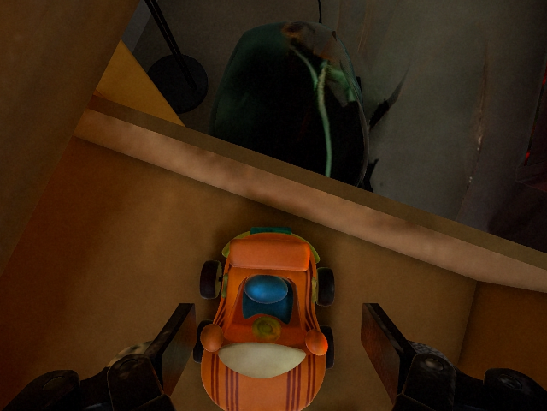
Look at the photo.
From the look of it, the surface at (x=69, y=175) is 22.5 cm from the camera.
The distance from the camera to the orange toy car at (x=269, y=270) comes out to 16.3 cm.
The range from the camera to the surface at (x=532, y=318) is 16.5 cm.
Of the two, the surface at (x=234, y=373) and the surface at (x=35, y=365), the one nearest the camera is the surface at (x=234, y=373).
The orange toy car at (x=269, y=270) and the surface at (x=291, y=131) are 31.3 cm apart.
